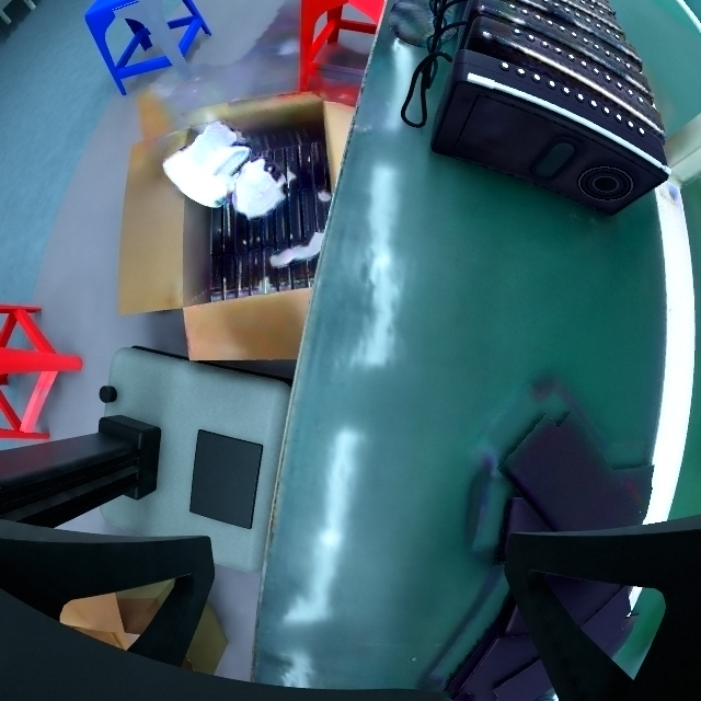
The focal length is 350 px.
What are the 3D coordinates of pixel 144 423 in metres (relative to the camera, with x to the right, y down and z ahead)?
(-0.463, 0.163, 0.691)

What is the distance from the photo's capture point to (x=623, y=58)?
0.513ft

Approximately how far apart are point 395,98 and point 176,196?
645mm

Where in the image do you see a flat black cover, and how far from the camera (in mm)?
[541, 478], 194 mm

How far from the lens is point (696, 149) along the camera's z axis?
0.548 ft

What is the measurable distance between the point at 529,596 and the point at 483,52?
27.2cm

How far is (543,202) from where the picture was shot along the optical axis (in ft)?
0.713

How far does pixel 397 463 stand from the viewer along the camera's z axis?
0.203 metres

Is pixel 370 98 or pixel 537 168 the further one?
pixel 370 98

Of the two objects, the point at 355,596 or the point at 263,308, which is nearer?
the point at 355,596

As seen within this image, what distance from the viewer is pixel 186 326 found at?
0.656 meters

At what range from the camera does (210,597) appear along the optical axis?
0.847 meters

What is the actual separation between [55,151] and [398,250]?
1697 millimetres

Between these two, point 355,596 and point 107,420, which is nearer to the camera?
point 355,596

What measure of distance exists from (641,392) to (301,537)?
10.52 inches

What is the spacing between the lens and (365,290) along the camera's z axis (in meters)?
0.211

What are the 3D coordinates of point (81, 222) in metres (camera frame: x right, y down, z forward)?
(-0.948, -0.450, 0.941)

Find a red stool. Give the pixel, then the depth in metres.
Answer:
(9, 365), 0.618 metres

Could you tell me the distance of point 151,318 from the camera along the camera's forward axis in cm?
91.5
